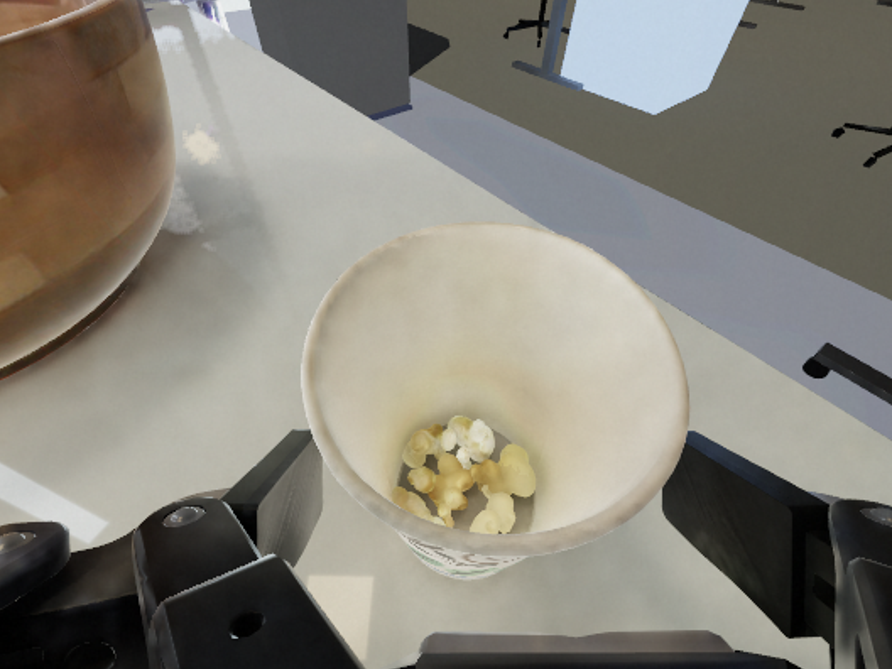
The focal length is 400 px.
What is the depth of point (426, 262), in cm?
12.3
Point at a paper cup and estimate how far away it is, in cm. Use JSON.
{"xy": [441, 313], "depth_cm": 13.9}
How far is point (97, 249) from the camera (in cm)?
18.0
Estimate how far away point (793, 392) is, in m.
0.209
